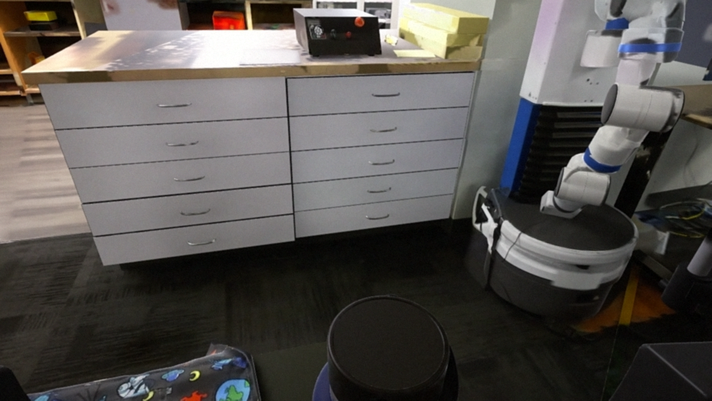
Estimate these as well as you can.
**Question:** At what distance from the camera does the spot at pixel (104, 317) appear? (Unit: metres)
**Answer:** 1.50

**Question:** Find the real distance, not the image one, between the spot at pixel (104, 317) and the spot at pixel (653, 326). (Unit: metres)
**Answer:** 2.13

**Question:** What's the distance from my viewpoint to the spot at pixel (591, 347)? (Unit: metres)
**Answer:** 1.45

**Question:** What depth does the camera see the spot at pixel (475, 347) at? (Unit: metres)
**Answer:** 1.44

**Question:** Guess how far the spot at pixel (450, 273) is from the lens. (Unit: metres)
**Answer:** 1.78

